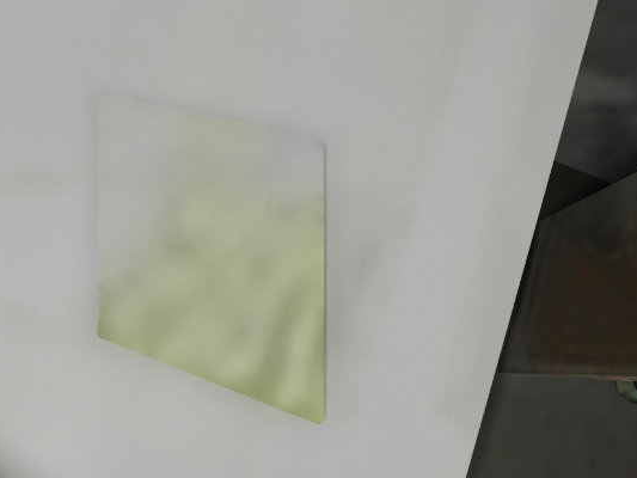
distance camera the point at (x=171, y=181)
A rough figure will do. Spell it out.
Sixteen centimetres.
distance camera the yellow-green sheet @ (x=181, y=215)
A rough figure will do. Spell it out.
Sixteen centimetres.
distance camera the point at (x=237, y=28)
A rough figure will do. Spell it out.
Eighteen centimetres.
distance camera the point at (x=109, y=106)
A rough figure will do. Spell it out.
Seventeen centimetres.
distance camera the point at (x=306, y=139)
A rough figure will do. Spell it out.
Seventeen centimetres.
